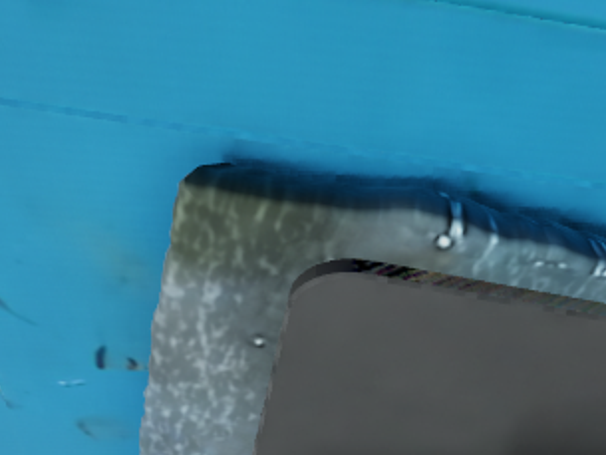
<question>Depth reading at the spot at (479, 422)? No need to be exact.</question>
<answer>Roughly 11 centimetres</answer>
<question>Between the spot at (211, 328) and the spot at (599, 279), how far is it? No need to be exact.</question>
<answer>Roughly 5 centimetres</answer>
<question>Quick one: the spot at (577, 126) nearer the lens than the spot at (205, 350)? (yes/no)</question>
<answer>Yes</answer>
<question>Estimate depth: the spot at (599, 279). No need to be exact.</question>
<answer>Roughly 9 centimetres</answer>
<question>Which has the larger depth value, the spot at (211, 328) or the spot at (316, 4)?</question>
<answer>The spot at (211, 328)</answer>
<question>how far is the spot at (205, 350) from the spot at (316, 4) in real life
No need to be exact.</question>
<answer>Roughly 5 centimetres</answer>
<question>What's the camera's distance to the spot at (175, 281)? No need to be exact.</question>
<answer>Roughly 10 centimetres</answer>
